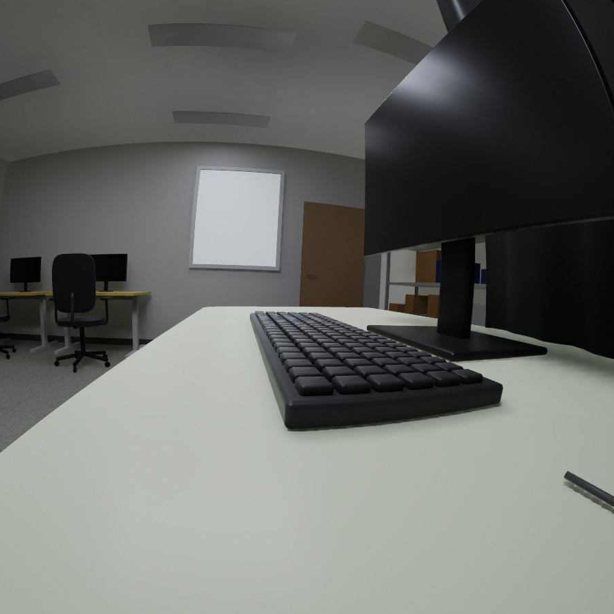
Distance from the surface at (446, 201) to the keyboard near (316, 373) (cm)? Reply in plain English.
I get 32.3 centimeters.

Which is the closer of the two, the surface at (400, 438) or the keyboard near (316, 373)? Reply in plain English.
Should be the surface at (400, 438).

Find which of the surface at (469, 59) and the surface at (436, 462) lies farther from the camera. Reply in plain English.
The surface at (469, 59) is the farther one.

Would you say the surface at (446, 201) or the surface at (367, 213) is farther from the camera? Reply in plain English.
The surface at (367, 213).

